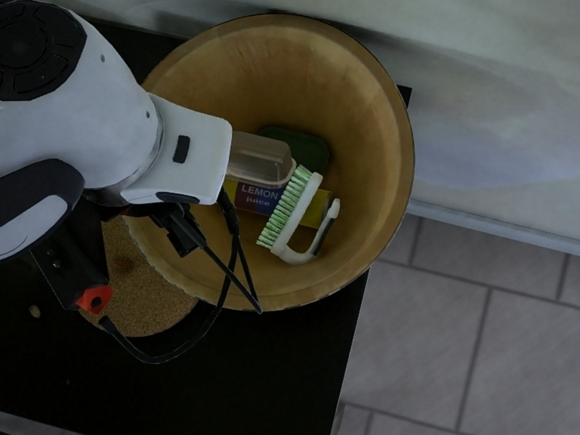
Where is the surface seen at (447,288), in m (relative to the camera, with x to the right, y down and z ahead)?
(0.325, 0.146, 1.672)

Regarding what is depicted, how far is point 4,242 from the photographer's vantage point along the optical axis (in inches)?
20.36

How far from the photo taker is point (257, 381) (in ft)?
3.10

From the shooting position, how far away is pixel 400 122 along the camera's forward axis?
823 millimetres

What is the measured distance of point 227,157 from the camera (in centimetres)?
60.5

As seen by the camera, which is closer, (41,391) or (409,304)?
(41,391)

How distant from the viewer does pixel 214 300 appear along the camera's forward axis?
81.3 centimetres

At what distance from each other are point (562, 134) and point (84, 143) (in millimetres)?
683

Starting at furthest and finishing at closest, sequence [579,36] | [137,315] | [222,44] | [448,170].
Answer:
[448,170], [137,315], [222,44], [579,36]

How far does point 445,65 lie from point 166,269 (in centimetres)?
37.5

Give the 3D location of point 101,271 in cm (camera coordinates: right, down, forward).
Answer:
(-14.3, 4.1, 61.6)

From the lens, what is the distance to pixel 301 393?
3.073 feet

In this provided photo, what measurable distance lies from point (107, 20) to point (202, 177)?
1.777 feet

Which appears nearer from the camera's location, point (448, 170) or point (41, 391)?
point (41, 391)

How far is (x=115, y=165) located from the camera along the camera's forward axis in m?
0.56

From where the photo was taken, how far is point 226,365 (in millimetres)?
951

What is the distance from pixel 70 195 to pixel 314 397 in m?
0.50
